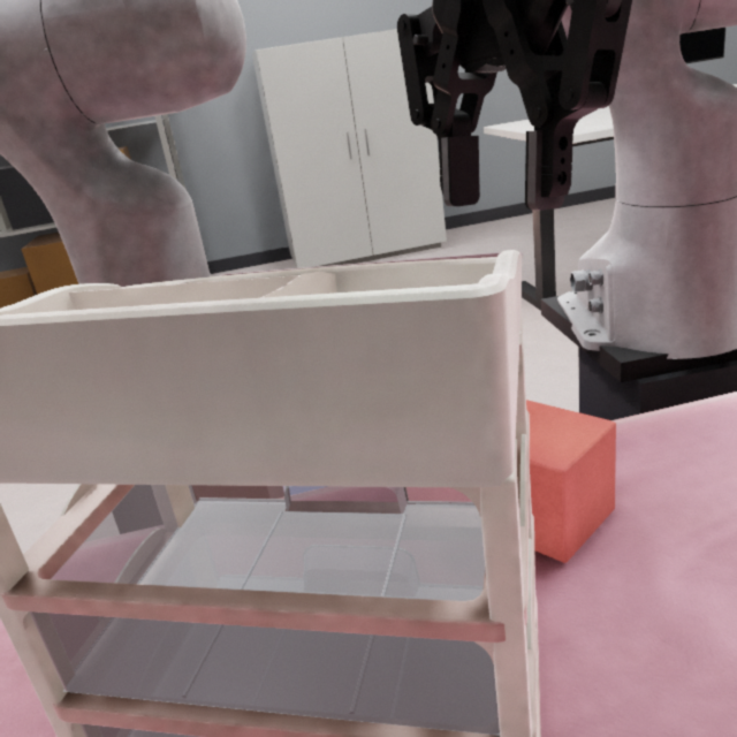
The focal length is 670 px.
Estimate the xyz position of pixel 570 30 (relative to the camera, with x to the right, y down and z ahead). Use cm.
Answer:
(8.7, -14.6, 29.2)

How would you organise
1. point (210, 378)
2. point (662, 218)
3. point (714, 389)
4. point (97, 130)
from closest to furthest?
point (210, 378)
point (97, 130)
point (662, 218)
point (714, 389)

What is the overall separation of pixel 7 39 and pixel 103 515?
0.359m

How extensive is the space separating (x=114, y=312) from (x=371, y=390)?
0.262 ft

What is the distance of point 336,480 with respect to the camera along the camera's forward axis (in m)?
0.211

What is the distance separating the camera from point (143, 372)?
0.206 meters

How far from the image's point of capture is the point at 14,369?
0.217m

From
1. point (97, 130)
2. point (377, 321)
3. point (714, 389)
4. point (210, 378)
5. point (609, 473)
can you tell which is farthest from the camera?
point (714, 389)

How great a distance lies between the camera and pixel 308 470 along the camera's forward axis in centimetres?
21.2

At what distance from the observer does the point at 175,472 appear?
0.736 ft

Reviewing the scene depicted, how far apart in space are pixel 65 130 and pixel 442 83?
0.315 metres

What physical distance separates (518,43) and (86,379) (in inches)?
9.43

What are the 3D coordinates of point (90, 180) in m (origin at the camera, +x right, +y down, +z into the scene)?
(-0.214, -0.145, 0.519)

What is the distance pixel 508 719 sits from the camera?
242 mm

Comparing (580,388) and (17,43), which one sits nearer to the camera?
(17,43)

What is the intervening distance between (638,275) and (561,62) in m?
0.356

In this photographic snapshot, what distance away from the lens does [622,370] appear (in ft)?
2.084

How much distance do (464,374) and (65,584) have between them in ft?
0.632

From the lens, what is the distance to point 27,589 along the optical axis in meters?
0.273

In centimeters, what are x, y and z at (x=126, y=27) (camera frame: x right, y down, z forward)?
(-16.8, -23.7, 46.8)

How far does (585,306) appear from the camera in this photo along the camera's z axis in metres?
0.760

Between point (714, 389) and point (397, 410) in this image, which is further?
point (714, 389)
